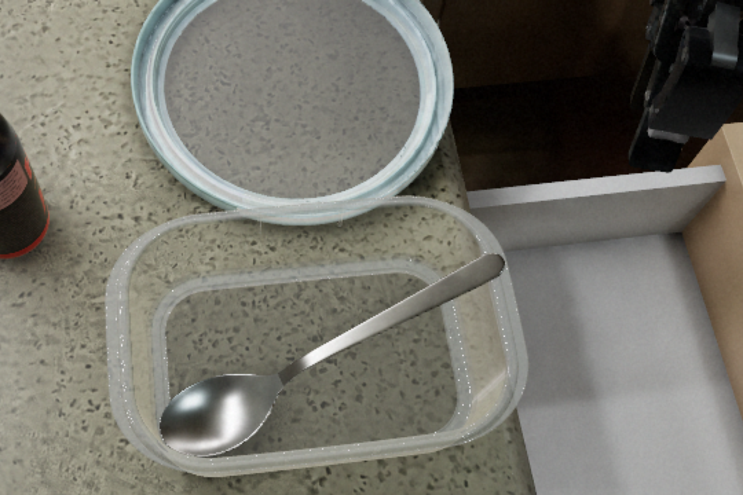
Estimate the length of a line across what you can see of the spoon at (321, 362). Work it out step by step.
True size: about 18.7 cm
Edge pixels: (164, 441), (502, 272)
Size in pixels = sqrt((502 - 164)^2 + (441 - 272)^2) = 378 px
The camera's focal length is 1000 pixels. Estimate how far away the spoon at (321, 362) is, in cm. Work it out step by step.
Distance from the camera = focal length * true size / size in pixels = 1000 * 18.7 / 378 = 49.5 cm
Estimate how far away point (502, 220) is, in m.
0.66
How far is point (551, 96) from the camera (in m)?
1.64
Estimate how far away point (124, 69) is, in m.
0.60
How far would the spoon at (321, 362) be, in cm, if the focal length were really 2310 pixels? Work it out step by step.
Distance from the camera = focal length * true size / size in pixels = 2310 * 18.7 / 378 = 114.3 cm
